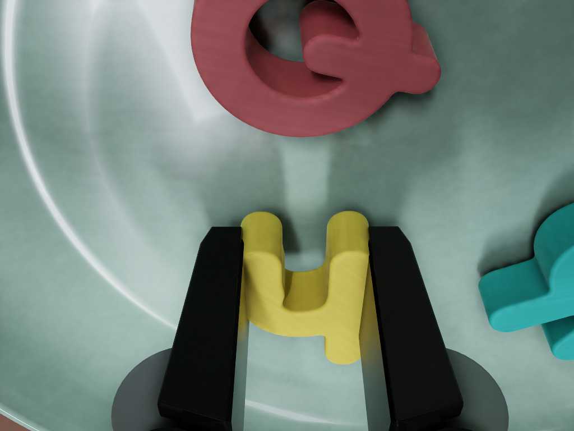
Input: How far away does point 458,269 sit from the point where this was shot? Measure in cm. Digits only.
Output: 13.4
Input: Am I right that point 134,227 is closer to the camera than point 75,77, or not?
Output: No
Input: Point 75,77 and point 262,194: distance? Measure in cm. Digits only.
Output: 4.0
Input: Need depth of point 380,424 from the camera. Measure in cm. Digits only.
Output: 9.0
